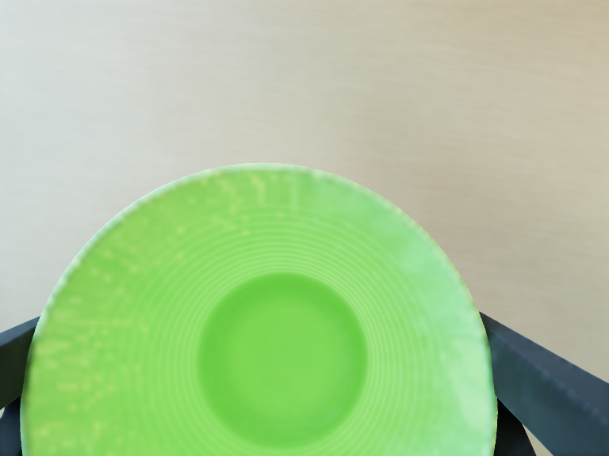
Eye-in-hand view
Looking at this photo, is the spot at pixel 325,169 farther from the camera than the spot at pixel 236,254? yes
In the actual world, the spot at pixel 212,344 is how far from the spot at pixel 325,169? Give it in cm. My estimate is 21.2 cm.
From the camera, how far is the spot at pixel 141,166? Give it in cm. It's roughly 35.0 cm from the lens.
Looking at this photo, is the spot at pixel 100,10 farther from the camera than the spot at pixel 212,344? yes
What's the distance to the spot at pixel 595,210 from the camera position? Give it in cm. Around 34.3 cm.
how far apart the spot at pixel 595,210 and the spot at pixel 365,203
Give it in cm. Estimated: 32.3 cm.
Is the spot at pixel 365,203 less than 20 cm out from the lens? yes
